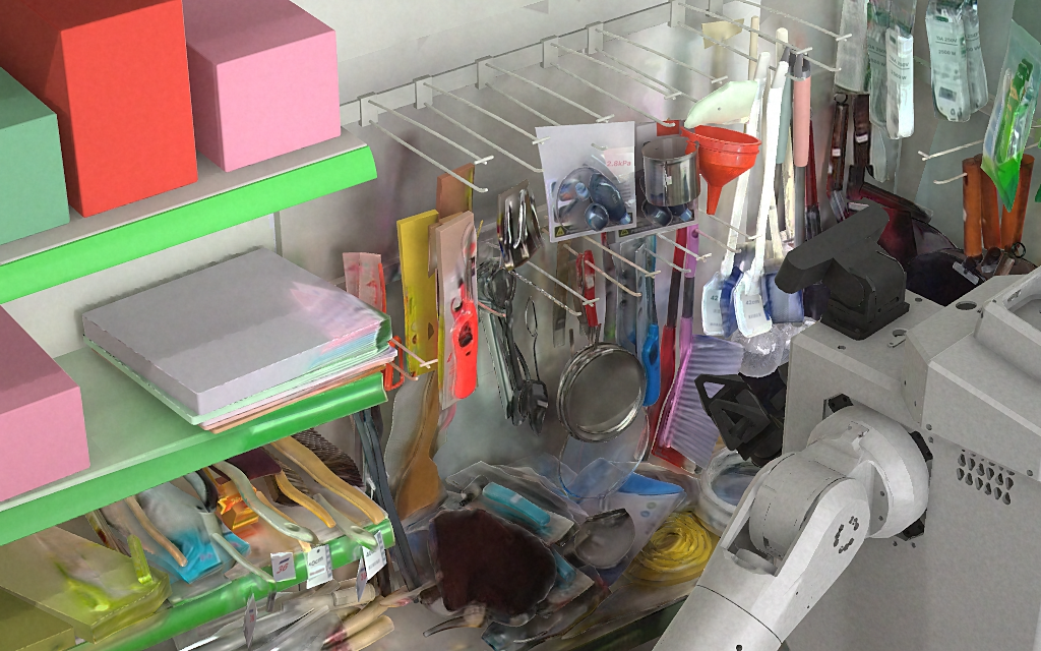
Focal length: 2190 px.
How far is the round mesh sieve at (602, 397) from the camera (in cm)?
350.8
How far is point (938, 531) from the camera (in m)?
2.50
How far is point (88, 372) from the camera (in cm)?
302.5
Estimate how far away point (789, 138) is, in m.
3.49
